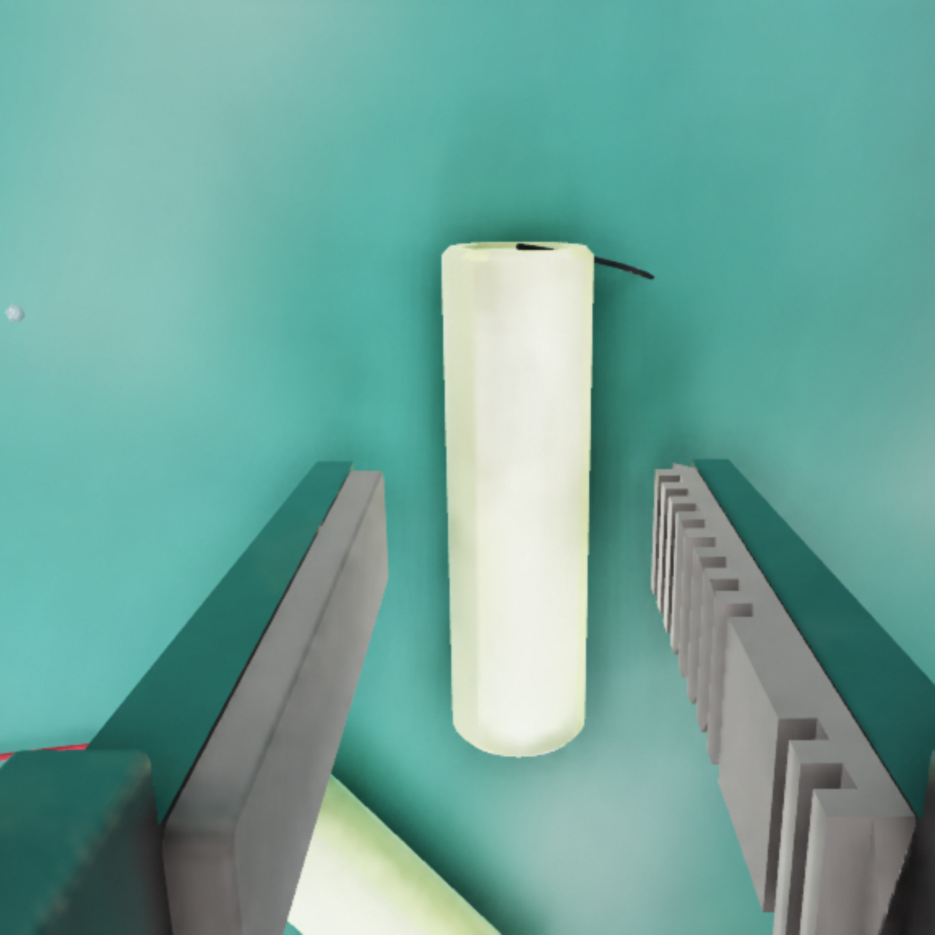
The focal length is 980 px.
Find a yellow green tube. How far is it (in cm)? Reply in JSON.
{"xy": [529, 667], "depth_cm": 9.8}
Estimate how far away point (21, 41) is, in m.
0.095
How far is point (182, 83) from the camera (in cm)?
9.6
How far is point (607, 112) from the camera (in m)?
0.097
